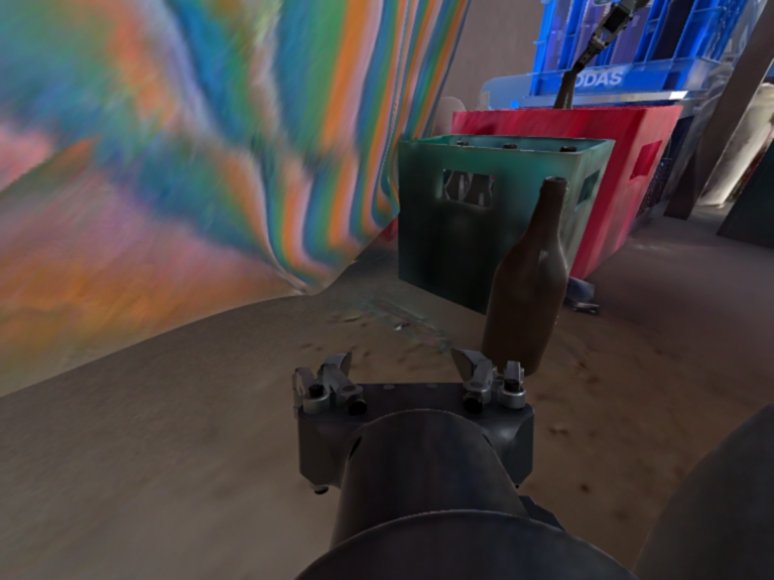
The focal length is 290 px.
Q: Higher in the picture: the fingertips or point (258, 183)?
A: In the picture, point (258, 183) appears higher than the fingertips.
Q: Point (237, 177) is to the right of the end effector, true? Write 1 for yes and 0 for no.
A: 0
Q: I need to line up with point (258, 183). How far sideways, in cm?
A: Roughly 12.8 centimetres left.
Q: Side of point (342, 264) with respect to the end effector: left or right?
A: Hmm, left.
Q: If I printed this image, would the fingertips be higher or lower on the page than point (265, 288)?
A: In the image, the fingertips appear lower than point (265, 288).
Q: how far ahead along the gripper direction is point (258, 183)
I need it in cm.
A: Point (258, 183): 4.6 centimetres.
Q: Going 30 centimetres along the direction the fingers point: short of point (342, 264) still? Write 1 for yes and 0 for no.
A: 0
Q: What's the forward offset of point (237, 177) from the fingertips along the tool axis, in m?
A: Point (237, 177) is 0.024 metres ahead.
